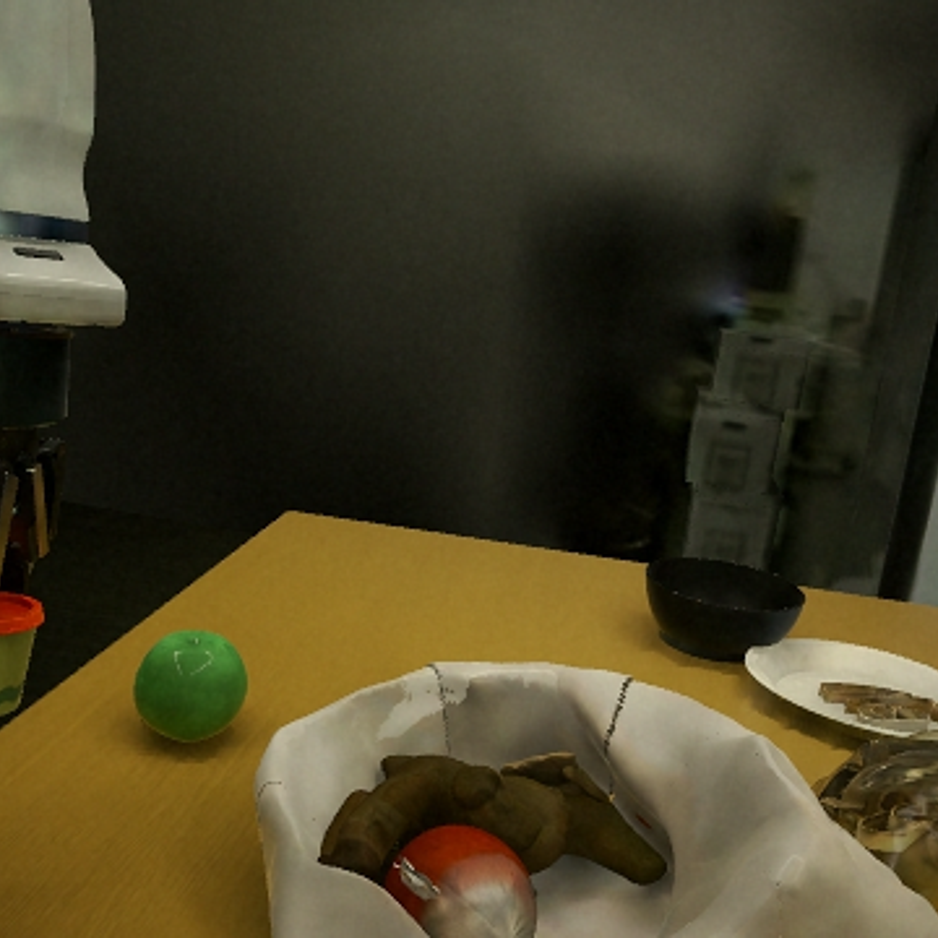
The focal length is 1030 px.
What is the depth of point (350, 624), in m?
1.05
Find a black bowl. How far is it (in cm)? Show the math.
Position in the image: (715, 621)
Endpoints: (649, 599), (794, 623)
Apparent size = sqrt((794 - 649)^2 + (623 - 599)^2) = 147 px
Real size ≈ 14.9 cm
Depth = focal length * real size / apparent size = 1030 * 14.9 / 147 = 104.4 cm
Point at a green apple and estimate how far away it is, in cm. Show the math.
Position in the image: (212, 673)
Endpoints: (166, 734), (217, 633)
Apparent size = sqrt((217 - 166)^2 + (734 - 633)^2) = 113 px
Real size ≈ 8.1 cm
Depth = focal length * real size / apparent size = 1030 * 8.1 / 113 = 73.8 cm
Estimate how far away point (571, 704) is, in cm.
68.3
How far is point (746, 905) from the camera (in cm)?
41.9
